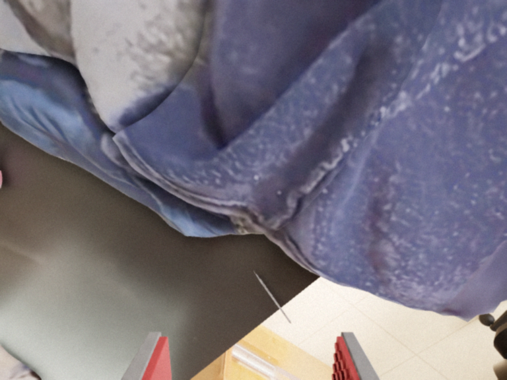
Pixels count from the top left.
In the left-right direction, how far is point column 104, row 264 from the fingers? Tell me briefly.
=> About 7.9cm to the left, I think.
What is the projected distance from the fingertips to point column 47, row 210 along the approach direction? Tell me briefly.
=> Approximately 3.3cm.
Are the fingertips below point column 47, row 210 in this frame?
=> Yes.
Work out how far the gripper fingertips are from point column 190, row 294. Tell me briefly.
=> About 5.4cm.
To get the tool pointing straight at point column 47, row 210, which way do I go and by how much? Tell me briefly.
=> 10.0cm to the left and 4.9cm up, roughly.
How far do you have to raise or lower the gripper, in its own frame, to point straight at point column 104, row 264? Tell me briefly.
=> Target offset 1.7cm up.
